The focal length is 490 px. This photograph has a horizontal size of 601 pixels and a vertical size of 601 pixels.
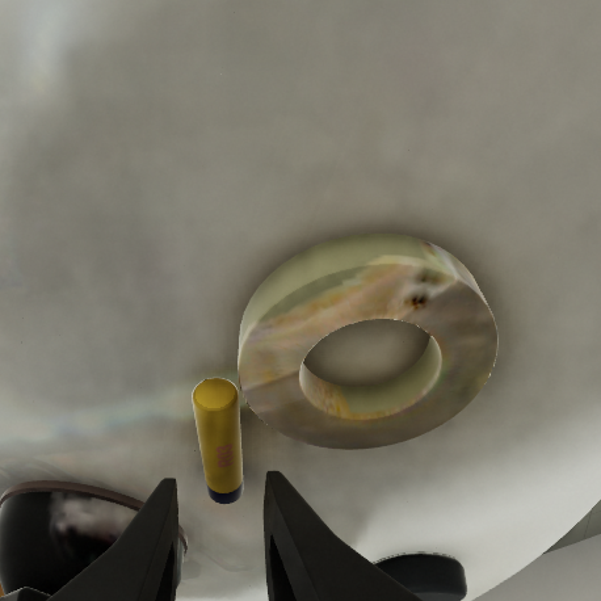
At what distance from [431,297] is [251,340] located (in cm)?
3.1

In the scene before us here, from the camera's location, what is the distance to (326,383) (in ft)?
0.337

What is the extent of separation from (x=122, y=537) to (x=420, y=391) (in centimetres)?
6.3

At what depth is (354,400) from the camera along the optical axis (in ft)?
0.334

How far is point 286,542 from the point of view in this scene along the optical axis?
76 millimetres

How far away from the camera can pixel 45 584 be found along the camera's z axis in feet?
0.355

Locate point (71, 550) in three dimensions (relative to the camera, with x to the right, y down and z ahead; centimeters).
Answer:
(-6.3, 7.1, 11.4)

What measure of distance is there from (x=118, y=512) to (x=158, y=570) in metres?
0.067

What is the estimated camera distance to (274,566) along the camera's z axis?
9.1 cm

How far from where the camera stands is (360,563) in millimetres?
64

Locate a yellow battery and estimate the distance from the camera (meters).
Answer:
[227, 437], 0.100 meters

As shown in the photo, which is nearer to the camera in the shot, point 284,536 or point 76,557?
point 284,536

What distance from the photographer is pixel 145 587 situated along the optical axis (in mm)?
59

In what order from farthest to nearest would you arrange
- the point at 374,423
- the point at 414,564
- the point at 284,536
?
the point at 414,564
the point at 374,423
the point at 284,536

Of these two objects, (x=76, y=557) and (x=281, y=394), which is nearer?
(x=281, y=394)

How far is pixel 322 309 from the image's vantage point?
0.079 metres

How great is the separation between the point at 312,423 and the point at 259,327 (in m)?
0.029

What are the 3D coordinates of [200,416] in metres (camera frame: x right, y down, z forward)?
(-0.020, 0.024, 0.096)

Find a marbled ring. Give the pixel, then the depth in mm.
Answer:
[295, 407], 94 mm
